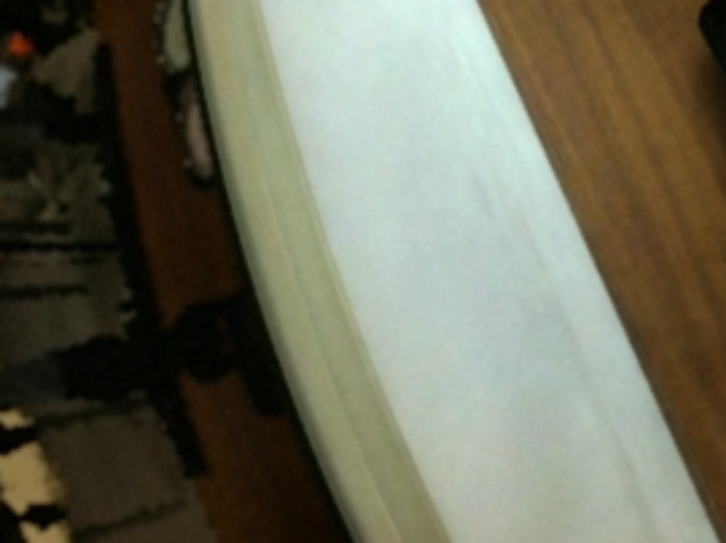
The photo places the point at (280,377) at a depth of 0.331 m.
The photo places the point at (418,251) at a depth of 0.396 m.
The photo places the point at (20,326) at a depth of 0.240 m.
